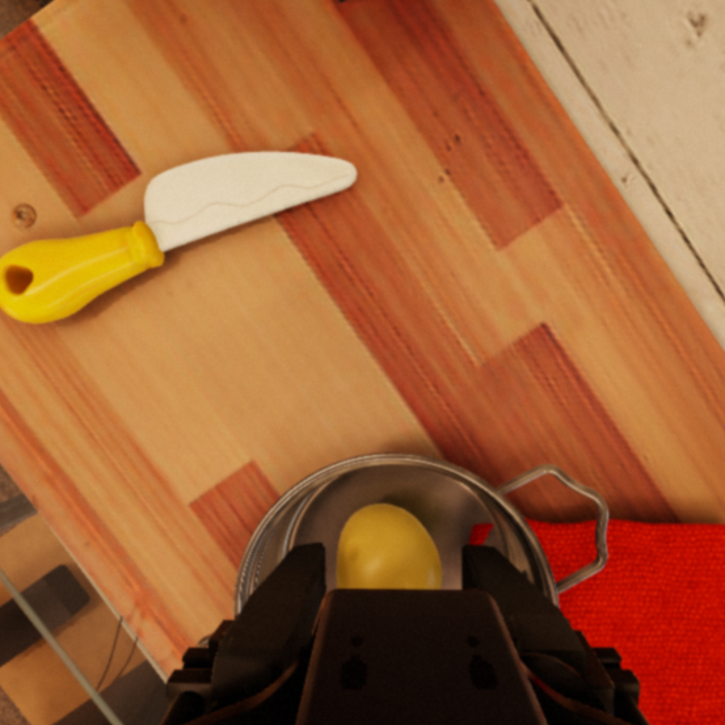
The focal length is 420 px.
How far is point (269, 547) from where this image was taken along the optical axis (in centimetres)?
13.9

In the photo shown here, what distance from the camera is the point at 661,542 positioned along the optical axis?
0.14 metres

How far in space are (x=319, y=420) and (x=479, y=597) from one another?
0.321 feet

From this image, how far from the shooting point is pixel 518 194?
5.86 inches

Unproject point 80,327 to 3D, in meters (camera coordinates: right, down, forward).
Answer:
(-0.102, -0.013, 0.159)

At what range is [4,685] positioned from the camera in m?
0.55

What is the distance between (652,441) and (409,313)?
102mm

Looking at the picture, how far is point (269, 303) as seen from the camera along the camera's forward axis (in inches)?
6.11

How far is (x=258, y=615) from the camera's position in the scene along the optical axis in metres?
0.10

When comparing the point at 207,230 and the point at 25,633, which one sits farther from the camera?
the point at 25,633

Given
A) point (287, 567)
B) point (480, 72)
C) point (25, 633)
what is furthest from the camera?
point (25, 633)

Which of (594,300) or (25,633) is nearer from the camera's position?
(594,300)

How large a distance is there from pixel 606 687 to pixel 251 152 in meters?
0.18

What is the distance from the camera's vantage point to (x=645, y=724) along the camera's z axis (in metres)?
0.08

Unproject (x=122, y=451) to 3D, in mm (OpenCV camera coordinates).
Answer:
(-88, 33, 161)

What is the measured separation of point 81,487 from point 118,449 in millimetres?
20

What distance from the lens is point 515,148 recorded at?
0.15 m
